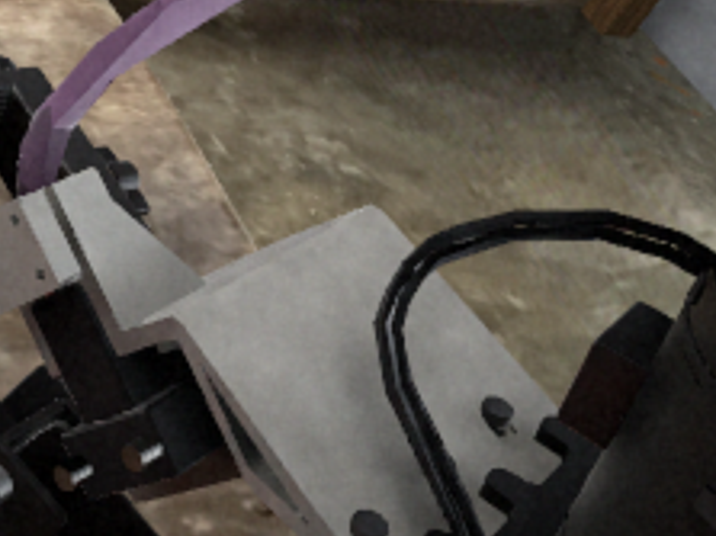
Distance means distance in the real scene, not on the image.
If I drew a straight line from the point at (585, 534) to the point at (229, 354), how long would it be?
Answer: 5.3 cm
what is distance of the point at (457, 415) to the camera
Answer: 20.8 cm
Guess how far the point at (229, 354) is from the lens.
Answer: 18.6 cm
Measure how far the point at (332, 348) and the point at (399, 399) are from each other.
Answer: 1.9 cm
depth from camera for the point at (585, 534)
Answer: 16.9 cm
